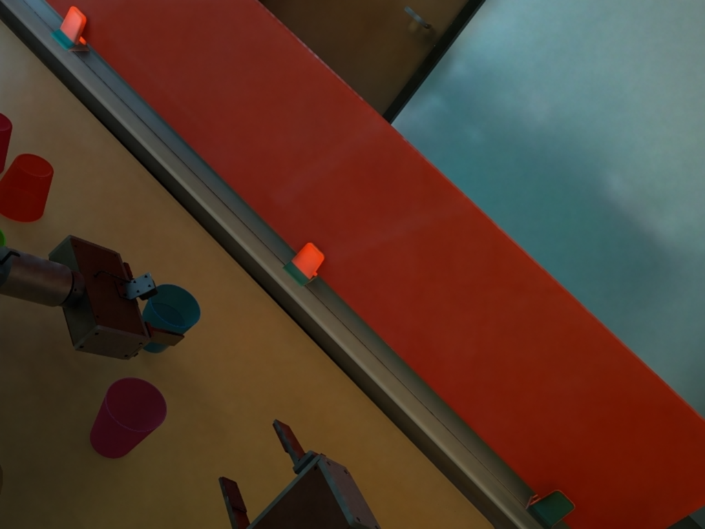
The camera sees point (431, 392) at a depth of 48.9 inches.
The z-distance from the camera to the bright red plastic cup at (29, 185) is 38.1 inches.
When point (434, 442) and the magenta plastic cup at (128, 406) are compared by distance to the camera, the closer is the magenta plastic cup at (128, 406).
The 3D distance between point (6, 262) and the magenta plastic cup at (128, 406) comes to 9.4 inches.
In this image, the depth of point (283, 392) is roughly 42.4 inches.
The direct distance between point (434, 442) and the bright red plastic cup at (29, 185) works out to 31.0 inches.
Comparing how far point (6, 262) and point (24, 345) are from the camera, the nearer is point (6, 262).
